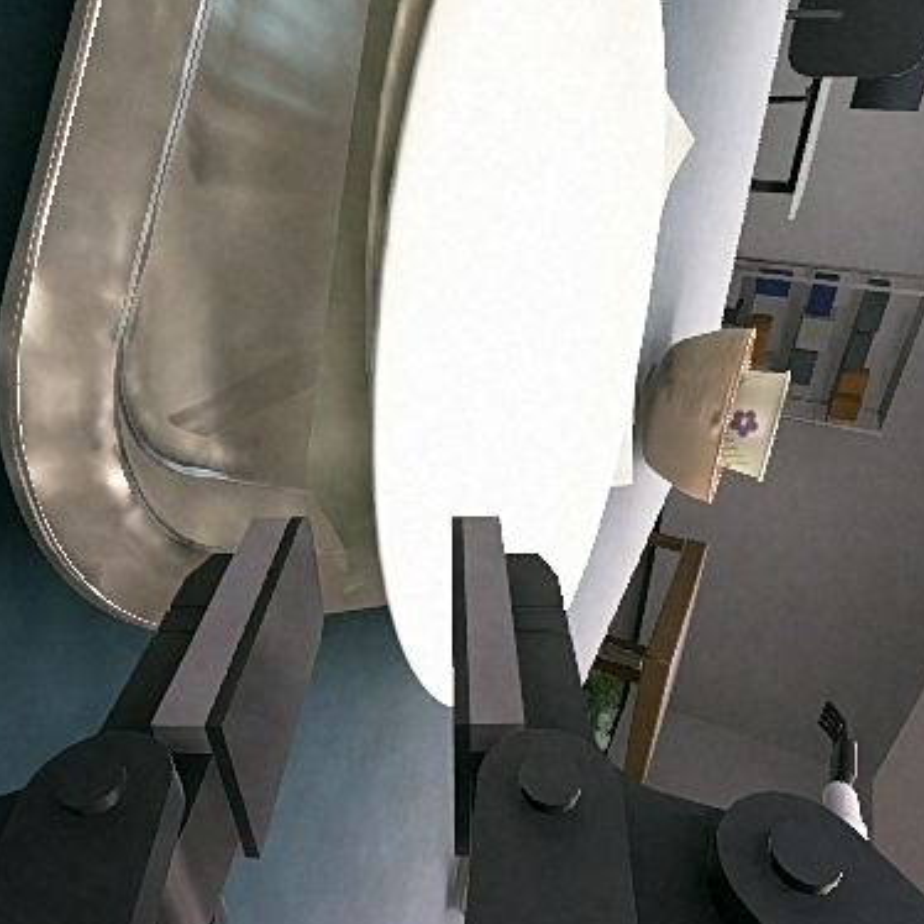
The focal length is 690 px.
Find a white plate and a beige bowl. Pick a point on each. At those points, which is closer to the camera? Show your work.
White plate: pixel (569, 16), depth ≈ 16.6 cm
Beige bowl: pixel (695, 441), depth ≈ 42.8 cm
Comparison: 16.6 < 42.8
Answer: white plate
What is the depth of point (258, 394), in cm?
11.7
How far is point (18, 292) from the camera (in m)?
0.065
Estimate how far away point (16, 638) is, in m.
0.088
